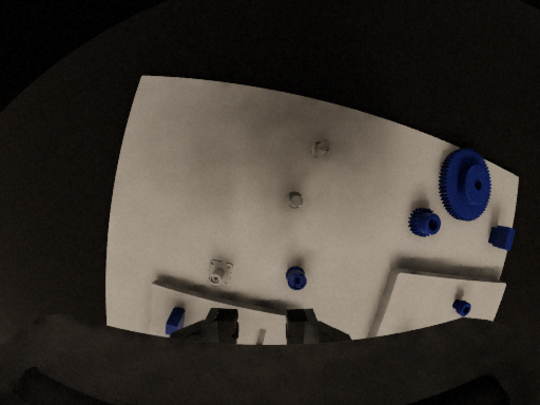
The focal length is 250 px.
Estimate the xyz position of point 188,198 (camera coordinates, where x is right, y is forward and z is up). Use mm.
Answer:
(-60, 177, 3)

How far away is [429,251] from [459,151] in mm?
88

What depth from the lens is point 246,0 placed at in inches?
6.93

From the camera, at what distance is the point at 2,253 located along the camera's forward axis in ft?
0.617

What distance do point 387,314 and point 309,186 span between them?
0.118m

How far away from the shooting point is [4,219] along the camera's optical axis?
7.32 inches

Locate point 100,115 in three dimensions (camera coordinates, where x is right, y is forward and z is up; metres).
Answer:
(-0.152, 0.181, 0.078)

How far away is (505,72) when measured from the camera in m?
0.176

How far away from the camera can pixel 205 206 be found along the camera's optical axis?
0.582ft

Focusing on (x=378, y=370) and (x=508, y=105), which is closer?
(x=378, y=370)

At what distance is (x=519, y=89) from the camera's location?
17.7 centimetres

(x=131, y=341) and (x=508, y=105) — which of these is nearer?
(x=131, y=341)

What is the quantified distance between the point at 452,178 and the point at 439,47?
137 millimetres

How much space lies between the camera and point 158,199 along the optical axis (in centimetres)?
17.7

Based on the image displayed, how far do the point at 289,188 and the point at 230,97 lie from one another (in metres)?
0.080

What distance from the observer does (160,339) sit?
3.04 inches
